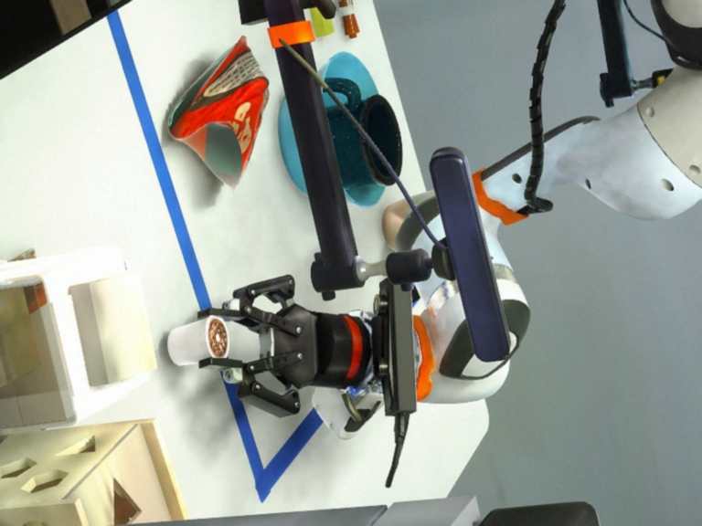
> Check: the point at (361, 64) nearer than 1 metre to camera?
no
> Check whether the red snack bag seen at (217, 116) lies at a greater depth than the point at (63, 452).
yes
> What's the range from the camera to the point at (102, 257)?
~1.49 metres
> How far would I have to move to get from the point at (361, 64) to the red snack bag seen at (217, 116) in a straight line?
~0.34 metres
